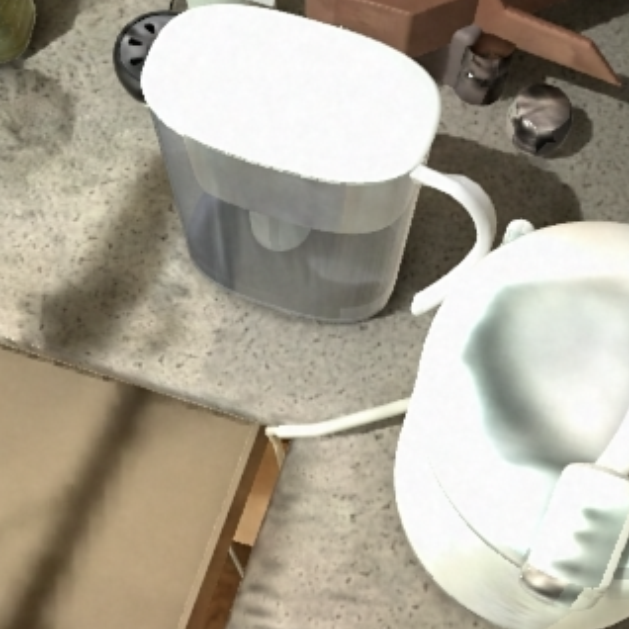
Operator: how long is the white oval lid
Robot: Approx. 21.0 centimeters
Operator: i need the depth for the white rice cooker located at (628,345)
Robot: Approx. 63.3 centimeters
Operator: distance from the water filter pitcher located at (262,228) to the white rice cooker located at (628,345)?
Robot: Approx. 29.6 centimeters
